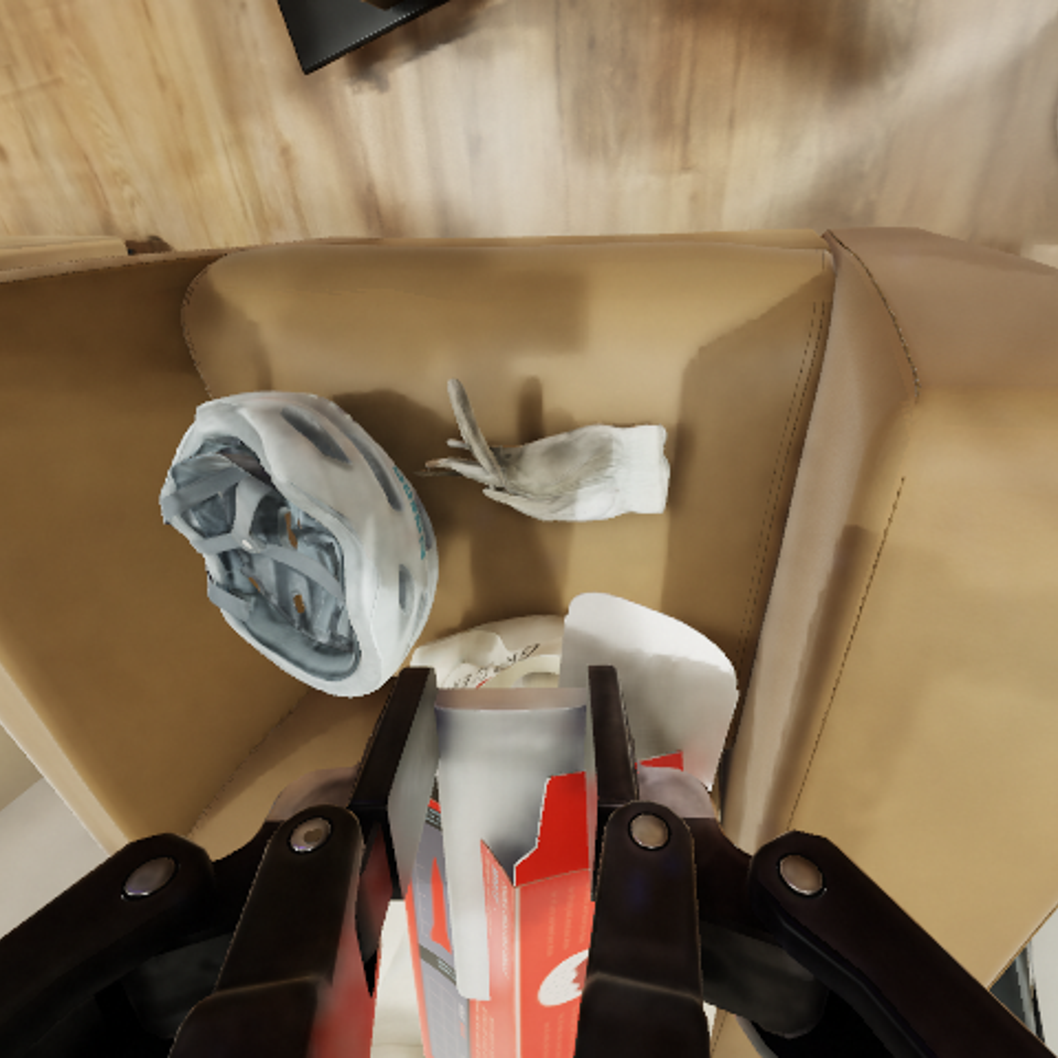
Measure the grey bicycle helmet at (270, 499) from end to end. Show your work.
Real size ≈ 22.2 cm
Edge pixels: (196, 419), (409, 648)
Apparent size = √((409 − 196)² + (648 − 419)²) = 313 px
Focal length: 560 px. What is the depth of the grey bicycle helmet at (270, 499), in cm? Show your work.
Depth = focal length × real size ÷ apparent size = 560 × 22.2 ÷ 313 = 39.7 cm
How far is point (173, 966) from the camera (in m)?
0.07
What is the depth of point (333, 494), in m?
0.37
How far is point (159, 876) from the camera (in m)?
0.07
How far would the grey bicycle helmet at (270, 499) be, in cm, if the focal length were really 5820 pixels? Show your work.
Depth = focal length × real size ÷ apparent size = 5820 × 22.2 ÷ 313 = 412.8 cm
